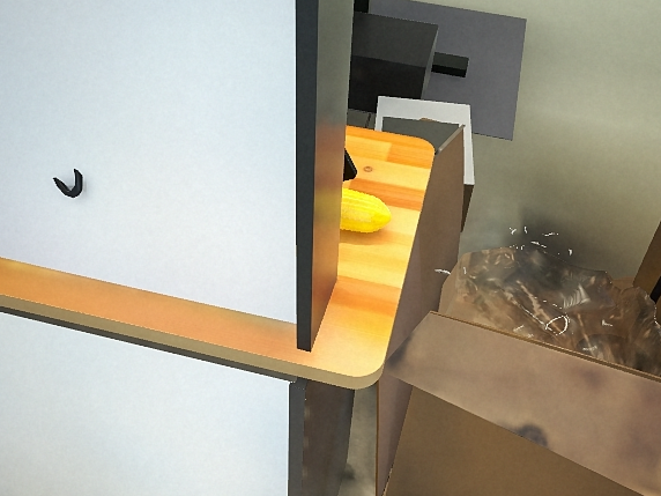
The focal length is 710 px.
- Using depth, how far is the point at (541, 487) from the point at (166, 330) in metres?
- 0.589 metres
- So how far is the point at (136, 319) from the point at (439, 325) in metres?
- 0.405 metres
- Of the point at (166, 330) and the point at (534, 83), which lies nearer to the camera?
- the point at (166, 330)
